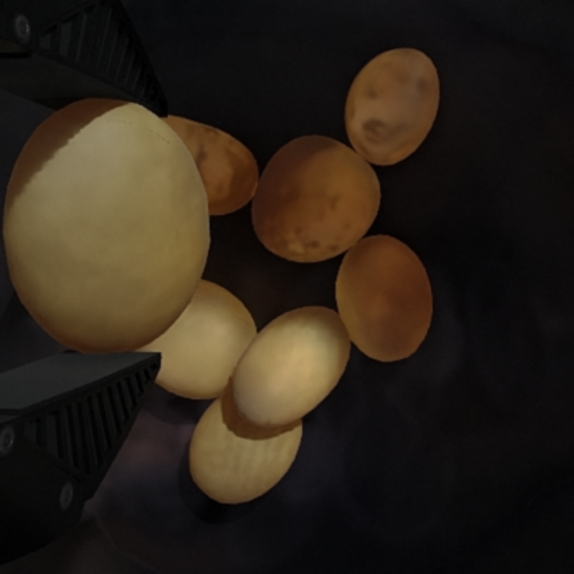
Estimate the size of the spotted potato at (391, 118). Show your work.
True size ~ 4.8 cm
Edges: (391, 50), (391, 164)
Apparent size = 164 - 50 = 114 px
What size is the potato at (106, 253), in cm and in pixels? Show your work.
True size ~ 6.8 cm
Edges: (106, 98), (106, 353)
Apparent size = 353 - 98 = 255 px
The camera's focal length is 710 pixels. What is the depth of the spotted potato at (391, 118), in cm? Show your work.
Depth = focal length * true size / apparent size = 710 * 4.8 / 114 = 29.9 cm
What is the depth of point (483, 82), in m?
0.316
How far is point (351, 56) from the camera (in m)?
0.328
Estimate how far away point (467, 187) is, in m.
0.313
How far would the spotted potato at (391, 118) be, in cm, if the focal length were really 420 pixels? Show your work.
Depth = focal length * true size / apparent size = 420 * 4.8 / 114 = 17.7 cm
